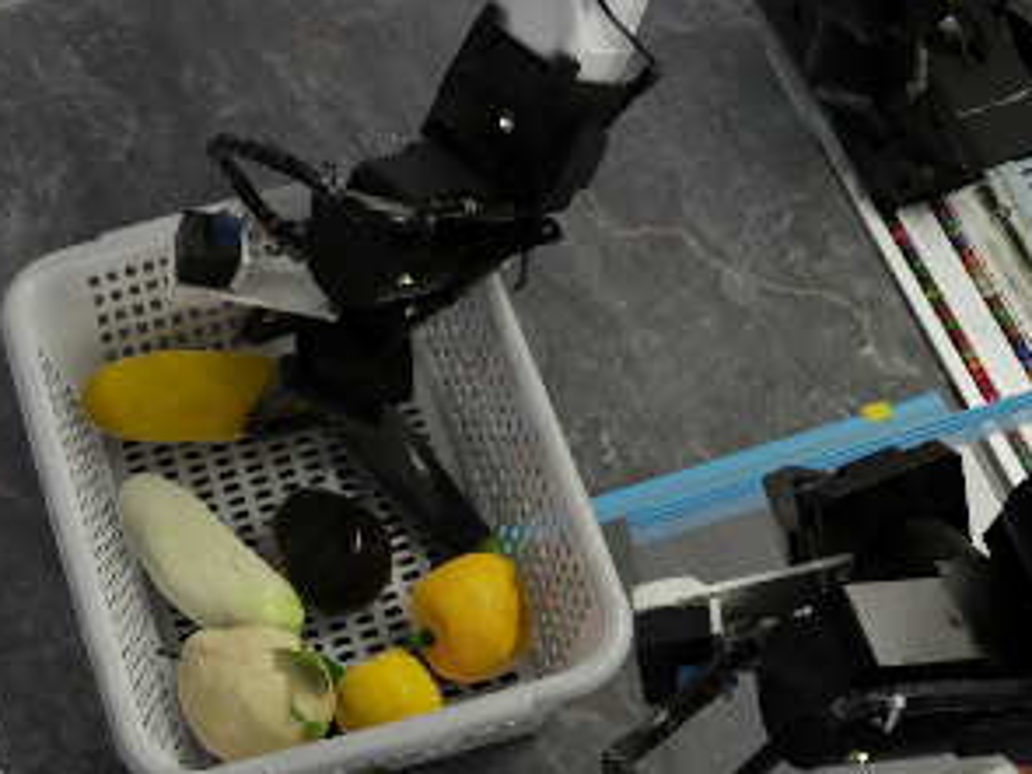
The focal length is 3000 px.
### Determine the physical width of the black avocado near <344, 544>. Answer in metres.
0.08

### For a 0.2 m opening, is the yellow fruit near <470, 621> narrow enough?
Yes

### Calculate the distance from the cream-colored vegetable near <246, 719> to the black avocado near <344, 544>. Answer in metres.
0.12

